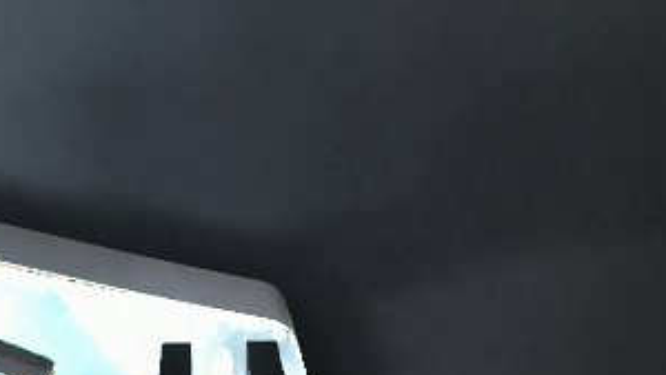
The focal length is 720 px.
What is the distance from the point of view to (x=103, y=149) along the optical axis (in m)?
0.17

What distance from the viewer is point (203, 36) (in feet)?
0.55

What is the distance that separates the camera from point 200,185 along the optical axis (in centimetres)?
18.2

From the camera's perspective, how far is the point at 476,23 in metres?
0.18

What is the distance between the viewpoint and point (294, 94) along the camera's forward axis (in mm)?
178

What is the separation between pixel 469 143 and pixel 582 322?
63 mm

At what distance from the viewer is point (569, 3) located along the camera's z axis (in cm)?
18.2

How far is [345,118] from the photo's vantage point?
18.2 cm

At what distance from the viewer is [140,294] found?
168mm

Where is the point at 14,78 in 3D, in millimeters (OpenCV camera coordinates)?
(-77, -26, 163)

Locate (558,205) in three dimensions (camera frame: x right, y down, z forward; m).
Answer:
(0.056, 0.004, 0.201)

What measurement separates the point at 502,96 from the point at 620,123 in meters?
0.03

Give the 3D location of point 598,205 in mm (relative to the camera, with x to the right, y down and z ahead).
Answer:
(66, 4, 203)

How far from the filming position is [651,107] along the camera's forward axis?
0.20 meters
